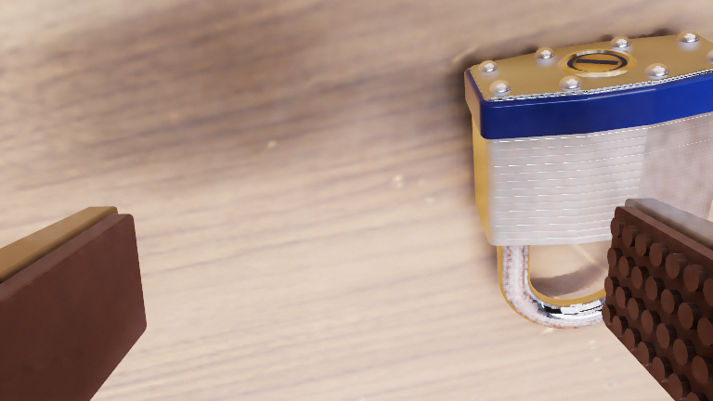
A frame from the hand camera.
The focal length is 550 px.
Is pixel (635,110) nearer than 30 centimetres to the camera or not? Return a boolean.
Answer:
true
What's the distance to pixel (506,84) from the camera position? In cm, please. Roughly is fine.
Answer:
11 centimetres
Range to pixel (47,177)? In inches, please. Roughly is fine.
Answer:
6 inches
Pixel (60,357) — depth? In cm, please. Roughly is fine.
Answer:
6 centimetres
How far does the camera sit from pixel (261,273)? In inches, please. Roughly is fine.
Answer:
6 inches
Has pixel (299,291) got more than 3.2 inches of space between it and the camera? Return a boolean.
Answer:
true
